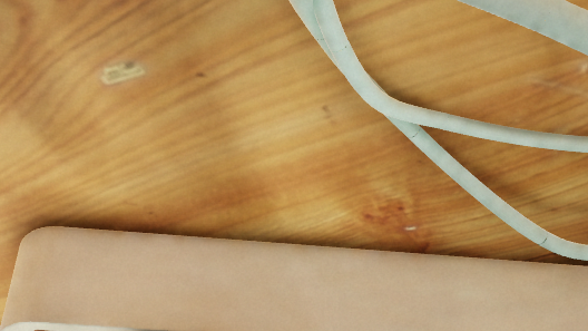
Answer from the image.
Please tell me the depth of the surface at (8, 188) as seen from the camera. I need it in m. 0.175
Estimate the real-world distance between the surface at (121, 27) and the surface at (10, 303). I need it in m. 0.075
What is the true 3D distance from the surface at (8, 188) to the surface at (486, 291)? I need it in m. 0.122
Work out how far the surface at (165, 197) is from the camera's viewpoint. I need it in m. 0.179
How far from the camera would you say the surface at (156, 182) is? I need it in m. 0.174
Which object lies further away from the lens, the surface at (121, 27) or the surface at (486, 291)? surface at (486, 291)
